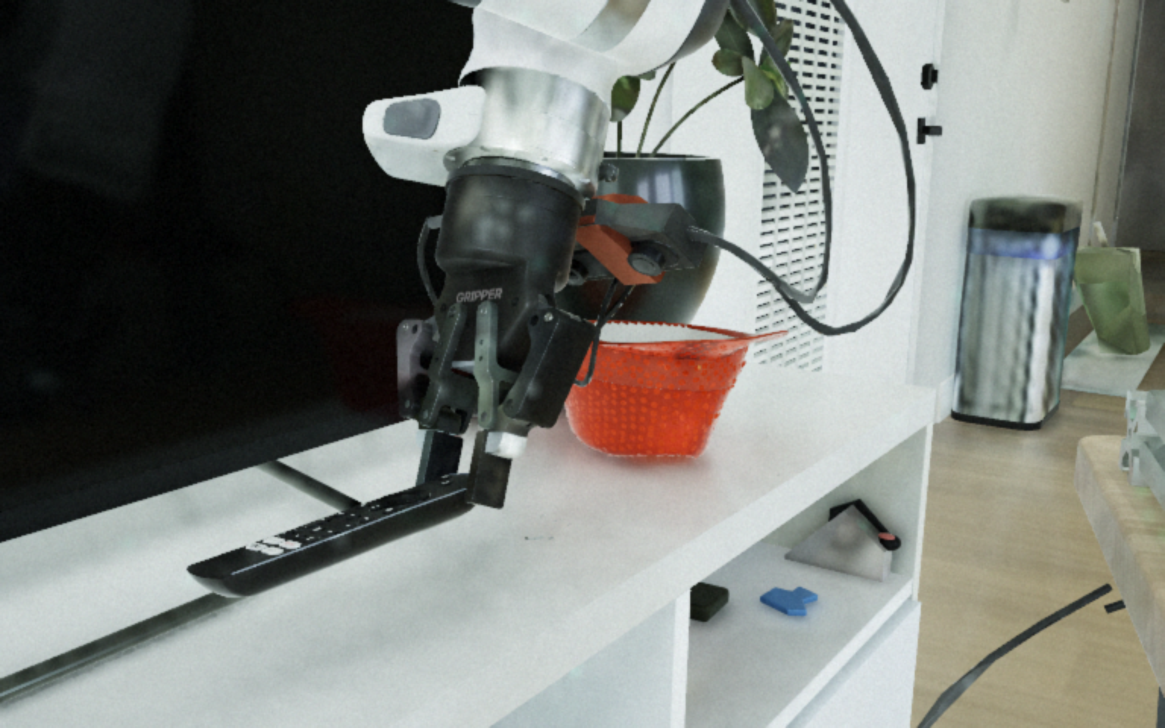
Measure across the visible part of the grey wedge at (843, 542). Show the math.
Real size ≈ 7.2 cm
Opposite edges: (837, 571), (853, 506)
Size in the image = √((853 − 837)² + (571 − 506)²) = 67 px
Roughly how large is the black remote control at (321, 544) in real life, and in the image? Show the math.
Real size ≈ 13.6 cm
Opposite edges: (203, 587), (465, 493)
Size in the image = √((465 − 203)² + (587 − 493)²) = 278 px
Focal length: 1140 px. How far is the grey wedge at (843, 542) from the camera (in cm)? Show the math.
Depth = focal length × real size ÷ size in the image = 1140 × 7.2 ÷ 67 = 122.5 cm
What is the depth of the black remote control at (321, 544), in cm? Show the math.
Depth = focal length × real size ÷ size in the image = 1140 × 13.6 ÷ 278 = 55.8 cm
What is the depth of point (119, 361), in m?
0.666
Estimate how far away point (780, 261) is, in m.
1.766
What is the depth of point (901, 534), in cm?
121.1
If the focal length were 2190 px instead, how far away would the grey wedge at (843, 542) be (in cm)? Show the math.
Depth = focal length × real size ÷ size in the image = 2190 × 7.2 ÷ 67 = 235.3 cm
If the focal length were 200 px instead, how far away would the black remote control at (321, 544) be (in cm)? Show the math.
Depth = focal length × real size ÷ size in the image = 200 × 13.6 ÷ 278 = 9.8 cm
